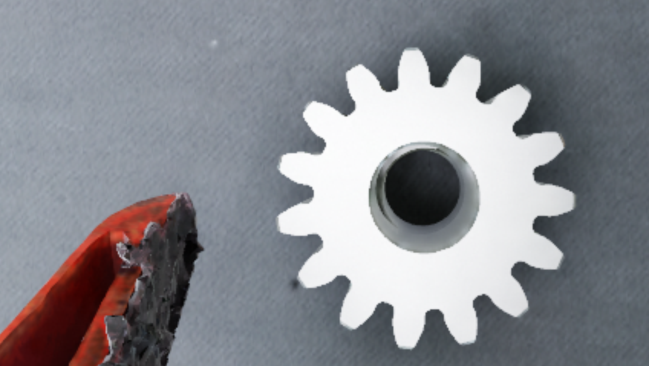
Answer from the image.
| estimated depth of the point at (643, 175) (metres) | 0.17 |
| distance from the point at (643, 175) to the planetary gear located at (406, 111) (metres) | 0.07 |
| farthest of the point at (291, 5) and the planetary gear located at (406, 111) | point at (291, 5) |
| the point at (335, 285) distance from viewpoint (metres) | 0.18 |
